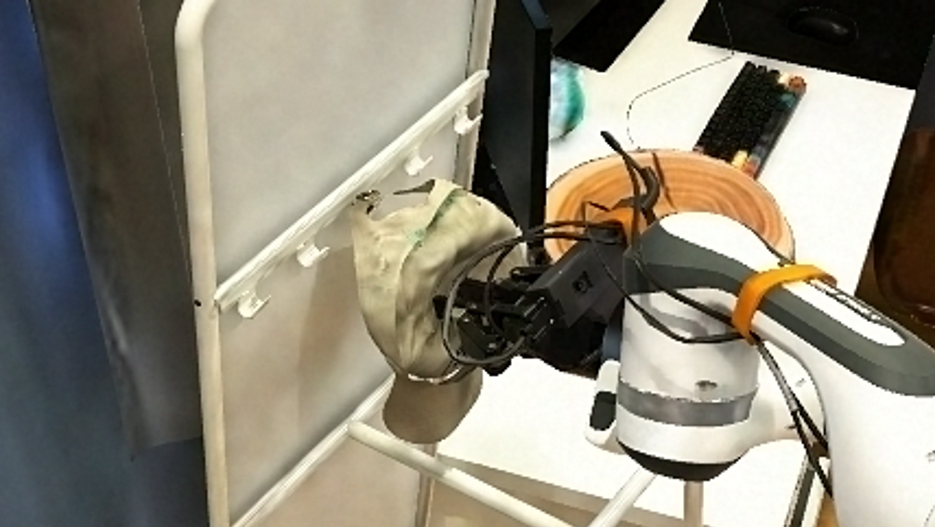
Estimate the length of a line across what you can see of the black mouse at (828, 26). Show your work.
Actual size ≈ 11.5 cm
Edges: (789, 15), (858, 35)
Size in the image = √((858 - 789)² + (35 - 15)²) = 72 px
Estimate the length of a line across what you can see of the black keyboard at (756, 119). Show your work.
Actual size ≈ 10.4 cm
Edges: (721, 100), (781, 133)
Size in the image = √((781 - 721)² + (133 - 100)²) = 68 px
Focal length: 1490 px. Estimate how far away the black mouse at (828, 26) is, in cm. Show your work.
Depth = focal length · actual size / size in the image = 1490 · 11.5 / 72 = 238.0 cm
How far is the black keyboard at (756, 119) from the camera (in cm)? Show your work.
Depth = focal length · actual size / size in the image = 1490 · 10.4 / 68 = 227.9 cm
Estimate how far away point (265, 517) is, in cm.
143.7
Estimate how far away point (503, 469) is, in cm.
179.3
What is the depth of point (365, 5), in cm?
115.3
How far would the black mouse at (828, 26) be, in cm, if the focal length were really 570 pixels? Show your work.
Depth = focal length · actual size / size in the image = 570 · 11.5 / 72 = 91.0 cm
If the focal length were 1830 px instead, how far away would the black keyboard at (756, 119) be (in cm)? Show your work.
Depth = focal length · actual size / size in the image = 1830 · 10.4 / 68 = 279.9 cm
